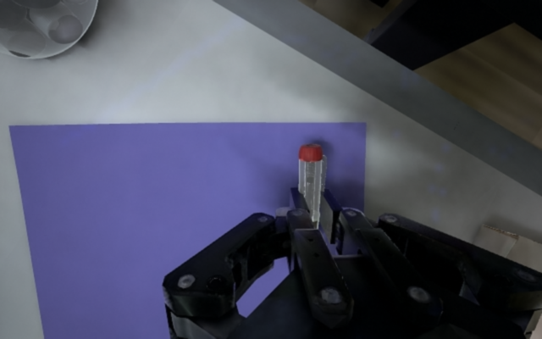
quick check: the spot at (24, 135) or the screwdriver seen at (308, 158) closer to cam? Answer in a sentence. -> That would be the screwdriver seen at (308, 158).
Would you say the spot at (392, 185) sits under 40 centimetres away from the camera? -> Yes
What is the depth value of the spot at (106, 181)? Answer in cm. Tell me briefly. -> Maybe 17.3 centimetres.
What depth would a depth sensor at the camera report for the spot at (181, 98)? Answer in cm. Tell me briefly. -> Roughly 16.9 centimetres.
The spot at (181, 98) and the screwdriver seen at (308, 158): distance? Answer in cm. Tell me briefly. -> roughly 10.2 centimetres
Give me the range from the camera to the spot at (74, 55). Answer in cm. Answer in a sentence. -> I'd say 16.3 centimetres.
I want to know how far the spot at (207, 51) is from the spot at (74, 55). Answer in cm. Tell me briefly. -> 9.3 centimetres or so.
